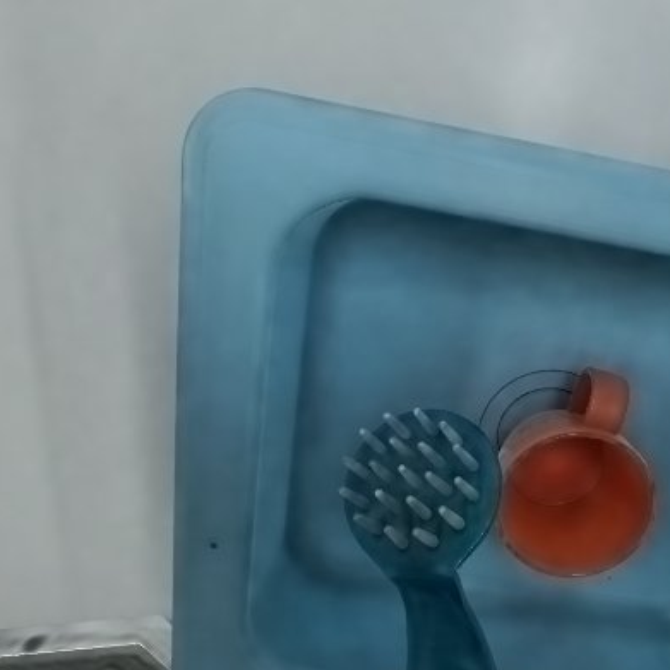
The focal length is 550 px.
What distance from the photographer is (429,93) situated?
23.0cm

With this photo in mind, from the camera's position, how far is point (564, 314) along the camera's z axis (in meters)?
0.20

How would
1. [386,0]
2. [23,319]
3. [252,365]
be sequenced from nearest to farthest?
[252,365], [386,0], [23,319]

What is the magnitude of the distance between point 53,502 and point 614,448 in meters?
0.28

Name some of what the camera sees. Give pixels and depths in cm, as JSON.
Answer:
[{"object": "blue utensil", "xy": [410, 477], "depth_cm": 12.0}, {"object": "orange cup", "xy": [600, 504], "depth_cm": 20.3}]

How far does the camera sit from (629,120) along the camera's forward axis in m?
0.21

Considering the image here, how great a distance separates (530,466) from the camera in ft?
0.71

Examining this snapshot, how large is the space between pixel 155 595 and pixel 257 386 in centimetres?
21.6

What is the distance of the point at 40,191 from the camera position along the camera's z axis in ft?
0.90

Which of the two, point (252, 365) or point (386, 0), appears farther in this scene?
point (386, 0)

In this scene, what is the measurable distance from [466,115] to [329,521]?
7.15 inches

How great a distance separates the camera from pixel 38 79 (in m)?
0.26

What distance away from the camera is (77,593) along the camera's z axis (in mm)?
329

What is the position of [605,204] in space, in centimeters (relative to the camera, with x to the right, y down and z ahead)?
(7.0, -3.3, 13.3)

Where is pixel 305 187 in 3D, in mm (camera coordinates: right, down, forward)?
(-5, -36, 148)

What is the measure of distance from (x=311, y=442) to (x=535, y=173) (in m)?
0.14

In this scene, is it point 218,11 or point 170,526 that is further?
point 170,526

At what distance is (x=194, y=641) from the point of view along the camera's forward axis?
19.6cm
